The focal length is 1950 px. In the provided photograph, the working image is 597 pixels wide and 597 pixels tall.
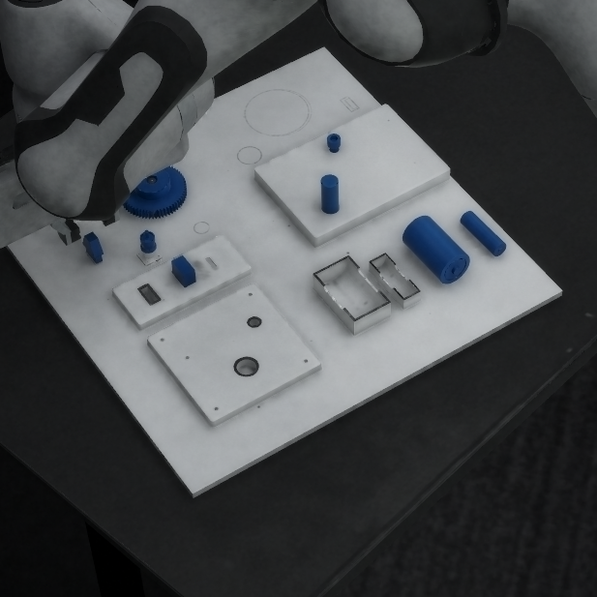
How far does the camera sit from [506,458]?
252.6 centimetres

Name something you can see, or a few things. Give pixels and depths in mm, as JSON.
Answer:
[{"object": "thin blue rod", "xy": [471, 223], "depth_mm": 1763}, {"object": "large blue cylinder", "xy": [452, 260], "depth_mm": 1712}, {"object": "blue block", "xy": [92, 238], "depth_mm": 1749}]

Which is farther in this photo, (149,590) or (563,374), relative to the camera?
(149,590)

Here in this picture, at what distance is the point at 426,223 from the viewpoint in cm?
173.8

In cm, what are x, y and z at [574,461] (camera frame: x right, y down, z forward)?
(35.7, 21.0, 251.9)

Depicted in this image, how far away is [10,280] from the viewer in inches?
69.54

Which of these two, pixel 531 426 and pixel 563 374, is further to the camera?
pixel 531 426

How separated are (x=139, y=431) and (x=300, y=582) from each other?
20.4cm

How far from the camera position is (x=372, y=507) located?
1597 mm

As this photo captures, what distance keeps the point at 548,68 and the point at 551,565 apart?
0.754m

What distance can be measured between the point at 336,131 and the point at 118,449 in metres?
0.396

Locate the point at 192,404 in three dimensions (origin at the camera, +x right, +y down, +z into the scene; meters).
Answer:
(-0.091, 0.091, 1.660)

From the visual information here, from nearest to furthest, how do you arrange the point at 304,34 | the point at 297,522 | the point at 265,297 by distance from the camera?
the point at 297,522 → the point at 265,297 → the point at 304,34

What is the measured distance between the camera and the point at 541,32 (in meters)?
1.188

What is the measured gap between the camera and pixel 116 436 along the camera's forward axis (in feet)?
5.416

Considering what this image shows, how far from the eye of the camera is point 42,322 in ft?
5.687

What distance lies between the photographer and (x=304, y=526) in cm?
158.7

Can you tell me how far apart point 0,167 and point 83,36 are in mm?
168
